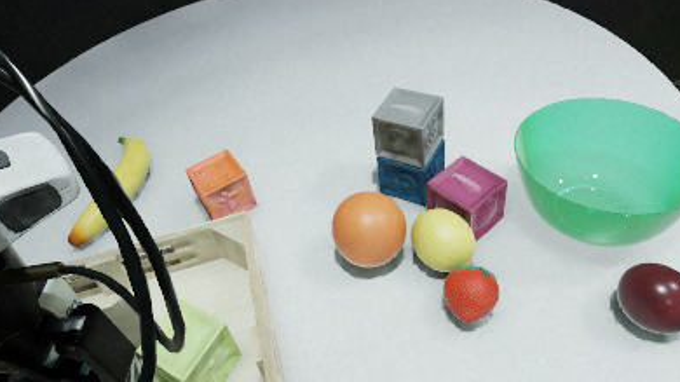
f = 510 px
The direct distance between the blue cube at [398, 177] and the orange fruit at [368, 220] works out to 9.8 centimetres.
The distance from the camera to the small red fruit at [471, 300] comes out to 40.9 centimetres.
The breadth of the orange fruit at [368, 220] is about 6.8 centimetres.
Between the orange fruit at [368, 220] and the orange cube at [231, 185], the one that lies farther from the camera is the orange cube.
